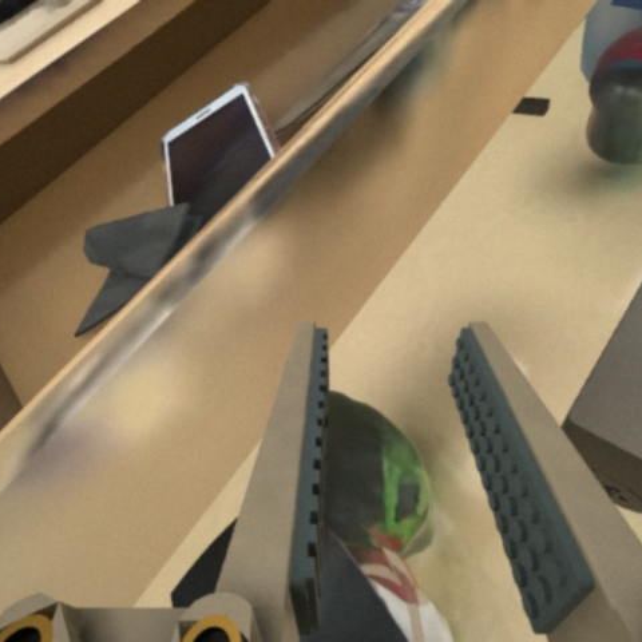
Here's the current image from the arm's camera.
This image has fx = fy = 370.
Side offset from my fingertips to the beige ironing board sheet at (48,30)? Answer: Left: 0.256 metres
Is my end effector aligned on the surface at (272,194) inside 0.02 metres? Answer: No
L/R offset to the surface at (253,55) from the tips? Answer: Left: 0.103 metres
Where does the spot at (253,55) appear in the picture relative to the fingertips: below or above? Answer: Above
